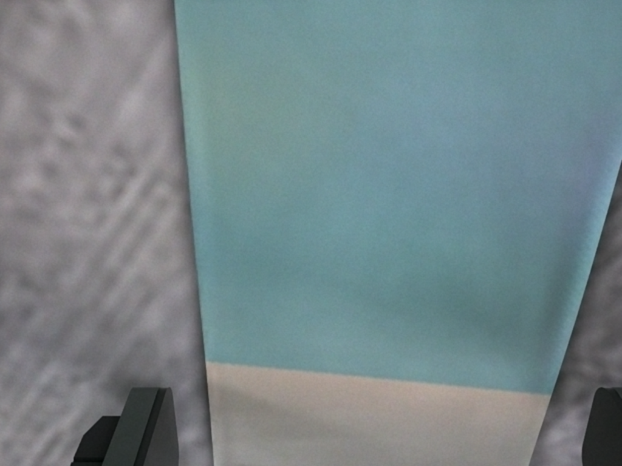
[request] Which way is the spot at pixel (577,455), left or right of the gripper jaws?
[reply] right
[request] I'm the arm. In my wrist camera, how far is the spot at pixel (577,455) above or below where I'm pointing?
[reply] down 0.8 in
[request] depth of the spot at pixel (577,455)
[reply] 5.8 in
